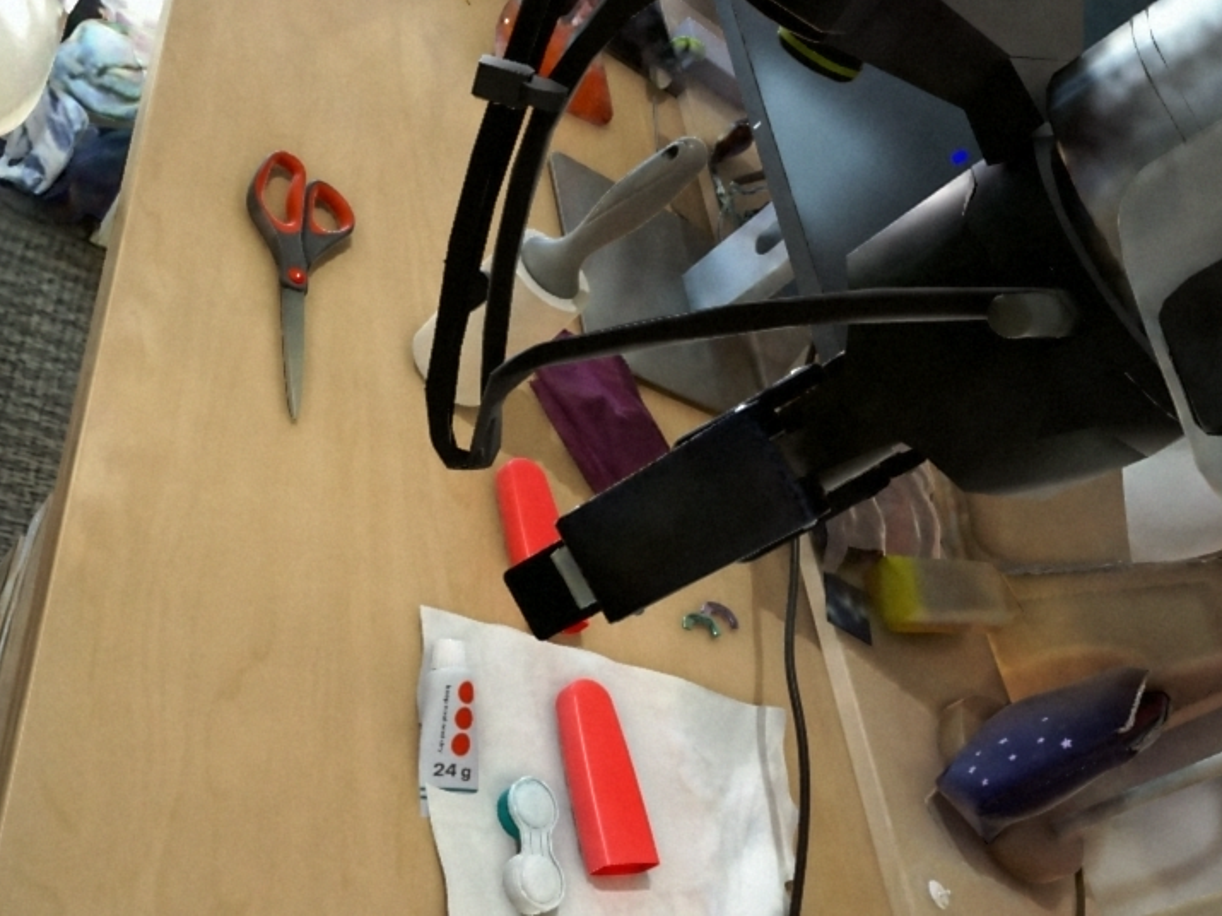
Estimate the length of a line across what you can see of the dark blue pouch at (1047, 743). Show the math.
Real span ≈ 15.7 cm
Opposite edges: (950, 803), (1144, 685)
Apparent span = √((1144 − 950)² + (803 − 685)²) = 227 px
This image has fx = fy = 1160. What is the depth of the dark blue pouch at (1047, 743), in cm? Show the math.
Distance = focal length × real span ÷ apparent span = 1160 × 15.7 ÷ 227 = 80.2 cm
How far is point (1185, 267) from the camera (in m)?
0.195
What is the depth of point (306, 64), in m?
0.874
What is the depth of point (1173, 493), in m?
0.706
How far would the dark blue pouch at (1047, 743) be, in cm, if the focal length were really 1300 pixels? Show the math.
Distance = focal length × real span ÷ apparent span = 1300 × 15.7 ÷ 227 = 89.9 cm
